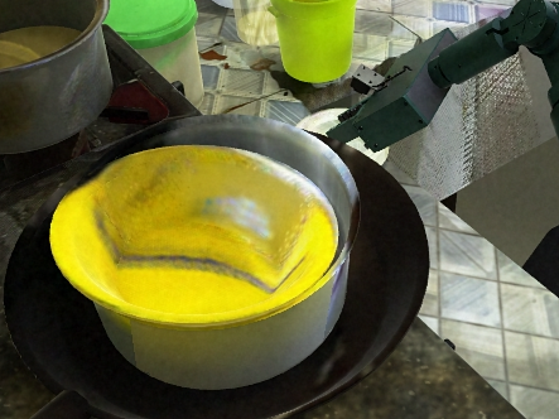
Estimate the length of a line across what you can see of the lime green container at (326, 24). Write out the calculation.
Actual size ~ 10.9 cm
Edge pixels: (275, 19), (354, 22)
Size in the image = sqrt((354 - 275)**2 + (22 - 19)**2) = 79 px
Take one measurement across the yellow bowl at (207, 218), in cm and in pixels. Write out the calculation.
Actual size ~ 19.6 cm
Edge pixels: (50, 235), (337, 235)
Size in the image = 337 - 50 = 287 px
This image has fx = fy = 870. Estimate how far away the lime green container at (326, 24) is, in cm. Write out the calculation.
Distance from the camera = focal length * actual size / size in the image = 870 * 10.9 / 79 = 120.0 cm
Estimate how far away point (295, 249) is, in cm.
64.5
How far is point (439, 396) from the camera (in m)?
0.644
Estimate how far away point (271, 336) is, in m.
0.588
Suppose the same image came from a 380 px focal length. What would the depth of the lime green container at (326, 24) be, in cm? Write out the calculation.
Distance from the camera = focal length * actual size / size in the image = 380 * 10.9 / 79 = 52.4 cm
